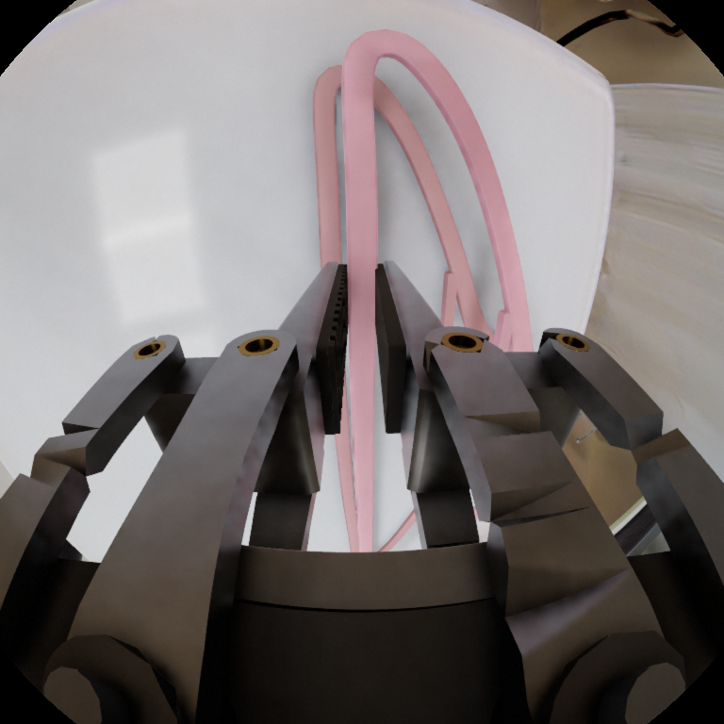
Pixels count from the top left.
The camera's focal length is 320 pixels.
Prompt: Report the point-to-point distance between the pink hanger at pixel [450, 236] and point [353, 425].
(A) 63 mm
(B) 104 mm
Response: (B)

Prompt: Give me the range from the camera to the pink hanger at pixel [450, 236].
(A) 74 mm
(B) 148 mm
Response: (B)

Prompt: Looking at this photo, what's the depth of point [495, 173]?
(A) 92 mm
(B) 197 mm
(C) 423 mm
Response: (A)

